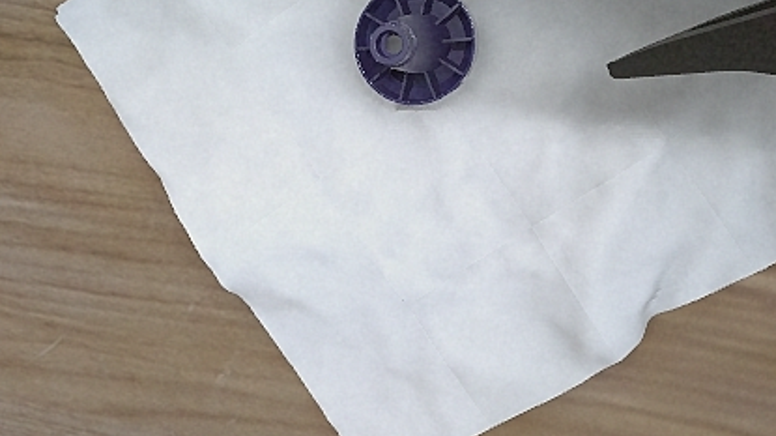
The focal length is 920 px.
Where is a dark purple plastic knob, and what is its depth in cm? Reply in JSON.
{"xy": [431, 58], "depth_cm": 26.1}
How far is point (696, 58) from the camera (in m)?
0.163
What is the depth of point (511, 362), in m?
0.294
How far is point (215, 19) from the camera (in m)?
0.296
